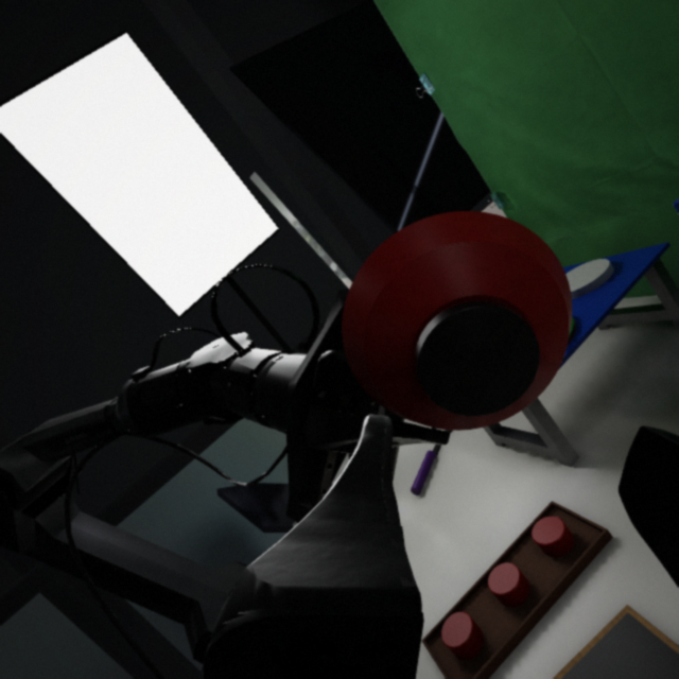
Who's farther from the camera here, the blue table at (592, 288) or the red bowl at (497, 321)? blue table
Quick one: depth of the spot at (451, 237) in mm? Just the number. 175
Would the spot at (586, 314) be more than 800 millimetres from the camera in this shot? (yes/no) No.
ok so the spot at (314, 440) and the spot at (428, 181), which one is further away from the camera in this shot spot at (428, 181)
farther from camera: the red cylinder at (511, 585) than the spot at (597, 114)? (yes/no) No.
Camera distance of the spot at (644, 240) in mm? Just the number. 691
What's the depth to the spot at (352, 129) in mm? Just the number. 1085
